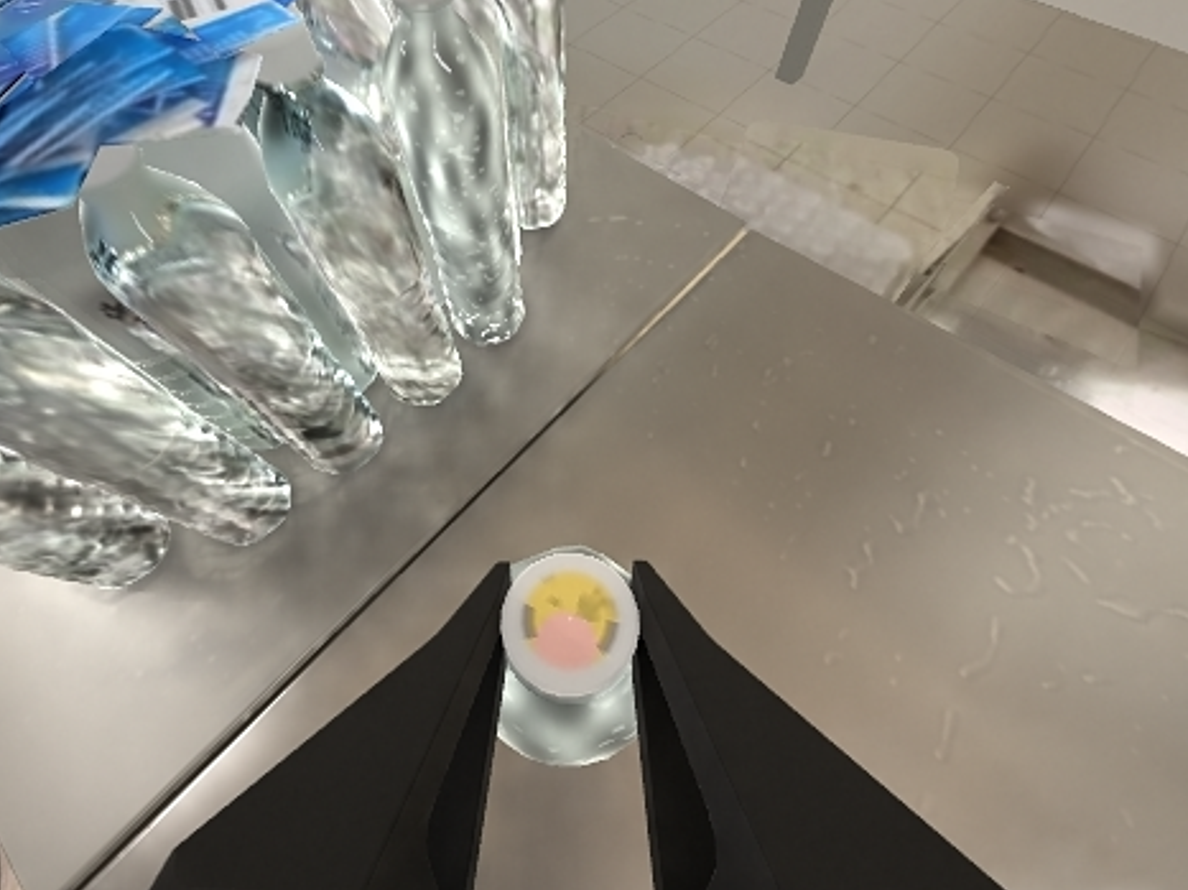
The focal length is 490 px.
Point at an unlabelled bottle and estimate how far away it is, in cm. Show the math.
Position in the image: (251, 350)
Opposite edges: (188, 358), (271, 262)
Size in pixels = √((271 − 188)² + (358 − 262)²) = 127 px
Actual size ≈ 6.0 cm
Distance from the camera = focal length × actual size / size in pixels = 490 × 6.0 / 127 = 23.1 cm
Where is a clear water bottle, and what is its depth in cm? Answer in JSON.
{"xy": [467, 238], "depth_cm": 31.9}
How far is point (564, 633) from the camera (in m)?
0.096
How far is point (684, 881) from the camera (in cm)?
7.9
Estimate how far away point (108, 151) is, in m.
0.170
